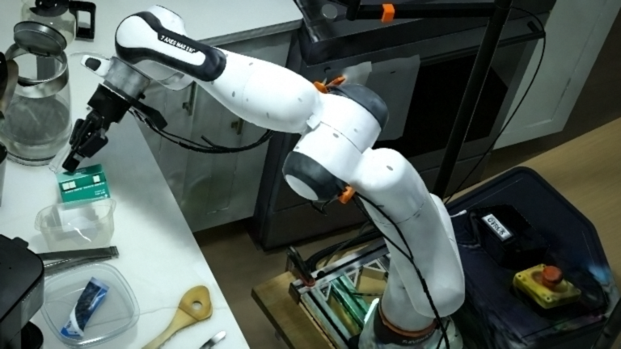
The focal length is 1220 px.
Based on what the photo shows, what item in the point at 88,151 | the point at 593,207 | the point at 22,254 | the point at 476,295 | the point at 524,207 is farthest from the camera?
the point at 593,207

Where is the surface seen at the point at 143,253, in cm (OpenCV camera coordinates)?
(-33.0, 15.6, 241.2)

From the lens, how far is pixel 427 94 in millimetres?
3364

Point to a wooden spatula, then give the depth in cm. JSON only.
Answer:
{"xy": [184, 307], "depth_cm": 233.4}

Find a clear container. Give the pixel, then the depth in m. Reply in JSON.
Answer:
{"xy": [72, 219], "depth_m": 2.314}

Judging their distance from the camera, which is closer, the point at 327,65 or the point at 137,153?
the point at 137,153

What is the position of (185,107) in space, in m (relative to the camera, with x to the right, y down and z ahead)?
(-0.310, -0.167, 3.028)

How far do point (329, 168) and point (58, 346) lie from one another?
0.627 m

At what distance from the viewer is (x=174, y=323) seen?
2.305 metres

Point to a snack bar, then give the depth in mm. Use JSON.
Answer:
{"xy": [91, 292], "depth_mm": 2305}

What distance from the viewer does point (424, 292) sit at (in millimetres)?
2180

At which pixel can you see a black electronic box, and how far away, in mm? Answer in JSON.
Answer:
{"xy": [498, 242], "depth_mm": 2490}

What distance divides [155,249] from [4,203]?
12.42 inches

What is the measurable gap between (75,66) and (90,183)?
17.83 inches

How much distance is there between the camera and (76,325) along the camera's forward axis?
224.4cm

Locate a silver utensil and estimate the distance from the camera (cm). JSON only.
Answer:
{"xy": [70, 260], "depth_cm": 236.4}

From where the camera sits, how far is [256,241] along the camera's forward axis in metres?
3.617

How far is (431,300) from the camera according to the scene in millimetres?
2125

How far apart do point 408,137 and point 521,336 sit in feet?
3.789

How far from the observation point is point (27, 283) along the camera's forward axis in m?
2.012

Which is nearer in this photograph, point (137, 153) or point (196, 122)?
point (137, 153)

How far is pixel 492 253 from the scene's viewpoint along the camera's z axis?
251.7 cm
